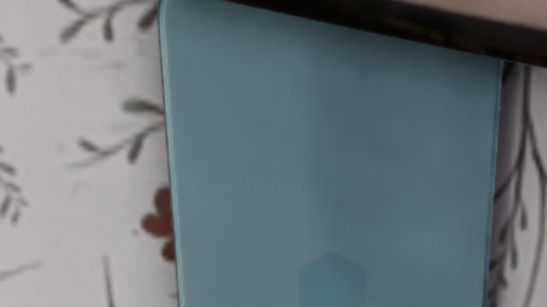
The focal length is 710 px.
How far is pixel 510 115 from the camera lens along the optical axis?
0.157 meters

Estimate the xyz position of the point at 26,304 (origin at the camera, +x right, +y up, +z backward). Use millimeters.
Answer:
(-60, -37, -180)

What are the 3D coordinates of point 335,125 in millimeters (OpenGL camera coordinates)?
(13, 6, -151)

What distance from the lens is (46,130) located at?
0.165m

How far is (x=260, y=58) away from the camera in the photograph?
14.8 centimetres

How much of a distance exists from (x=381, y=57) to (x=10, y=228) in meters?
0.096

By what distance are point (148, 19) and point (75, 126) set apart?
0.099ft

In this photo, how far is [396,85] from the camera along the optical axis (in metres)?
0.148

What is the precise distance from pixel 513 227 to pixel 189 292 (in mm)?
77

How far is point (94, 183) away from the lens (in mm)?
168

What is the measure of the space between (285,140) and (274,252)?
1.05 inches

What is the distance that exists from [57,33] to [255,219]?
6.0cm

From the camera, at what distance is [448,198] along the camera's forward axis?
0.509 feet

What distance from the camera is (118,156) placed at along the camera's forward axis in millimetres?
166

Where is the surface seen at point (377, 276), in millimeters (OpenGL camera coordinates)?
(24, -28, -162)

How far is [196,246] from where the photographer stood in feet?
0.534

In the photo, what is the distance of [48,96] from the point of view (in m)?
0.162

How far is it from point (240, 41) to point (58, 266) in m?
0.073
